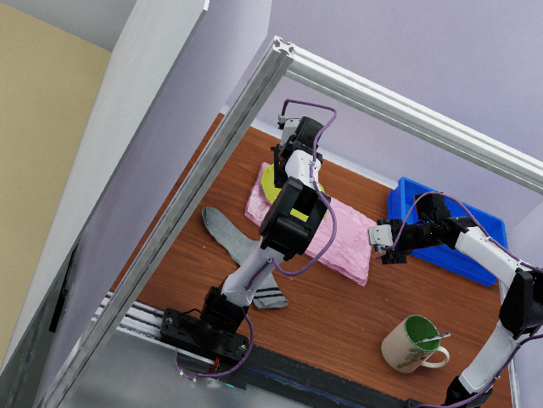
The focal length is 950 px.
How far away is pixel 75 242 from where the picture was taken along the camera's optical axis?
4.851 ft

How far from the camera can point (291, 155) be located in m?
1.99

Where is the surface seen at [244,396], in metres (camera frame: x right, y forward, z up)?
(-0.057, 2.036, -0.410)

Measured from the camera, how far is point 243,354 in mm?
2073

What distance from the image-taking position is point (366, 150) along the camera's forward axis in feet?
8.88

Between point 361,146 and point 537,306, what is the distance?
0.85m

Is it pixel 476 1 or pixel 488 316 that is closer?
pixel 476 1

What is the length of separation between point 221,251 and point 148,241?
2.691 feet

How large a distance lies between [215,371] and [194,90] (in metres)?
0.74

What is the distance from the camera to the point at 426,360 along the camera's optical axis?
2370 millimetres

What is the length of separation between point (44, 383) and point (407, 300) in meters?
1.02

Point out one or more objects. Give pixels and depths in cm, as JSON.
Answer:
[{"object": "grey sock", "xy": [222, 235], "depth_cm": 230.5}, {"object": "mug", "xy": [404, 349], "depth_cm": 224.8}]

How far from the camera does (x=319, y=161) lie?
198.7cm

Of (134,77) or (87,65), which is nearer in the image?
(134,77)

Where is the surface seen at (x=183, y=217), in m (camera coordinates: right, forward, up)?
(-0.128, 1.387, -0.019)

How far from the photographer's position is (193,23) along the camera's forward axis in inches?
47.01

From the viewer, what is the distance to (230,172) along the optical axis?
246.0 centimetres

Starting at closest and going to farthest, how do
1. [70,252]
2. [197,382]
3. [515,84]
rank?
[70,252], [197,382], [515,84]
